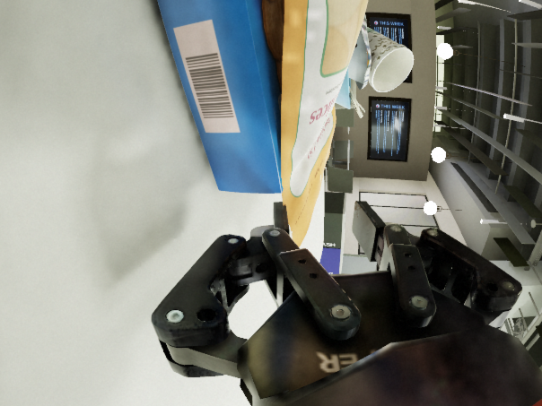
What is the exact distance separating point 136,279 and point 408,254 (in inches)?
4.18

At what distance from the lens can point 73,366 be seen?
0.207ft

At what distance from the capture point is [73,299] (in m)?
0.07

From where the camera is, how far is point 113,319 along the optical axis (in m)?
0.08

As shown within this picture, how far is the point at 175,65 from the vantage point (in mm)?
110

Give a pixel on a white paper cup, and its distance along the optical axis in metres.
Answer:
[386, 77], 0.416 metres

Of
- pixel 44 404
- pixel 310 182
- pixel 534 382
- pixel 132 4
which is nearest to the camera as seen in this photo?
pixel 534 382

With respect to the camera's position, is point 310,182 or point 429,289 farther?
point 310,182

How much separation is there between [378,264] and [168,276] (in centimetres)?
10.2

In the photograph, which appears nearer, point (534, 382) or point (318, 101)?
point (534, 382)

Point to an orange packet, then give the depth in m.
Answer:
(308, 125), 0.145 m

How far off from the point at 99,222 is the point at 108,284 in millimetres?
22

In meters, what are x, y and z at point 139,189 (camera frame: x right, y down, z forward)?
(-0.050, -0.005, 0.098)

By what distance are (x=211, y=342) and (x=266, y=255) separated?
51 mm

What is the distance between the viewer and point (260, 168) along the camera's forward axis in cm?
13.8

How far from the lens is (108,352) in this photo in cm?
7.9

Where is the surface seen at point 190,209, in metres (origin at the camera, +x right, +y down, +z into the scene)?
(-0.040, 0.003, 0.134)

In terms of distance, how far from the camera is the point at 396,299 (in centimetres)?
8.0

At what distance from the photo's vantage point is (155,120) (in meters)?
0.10
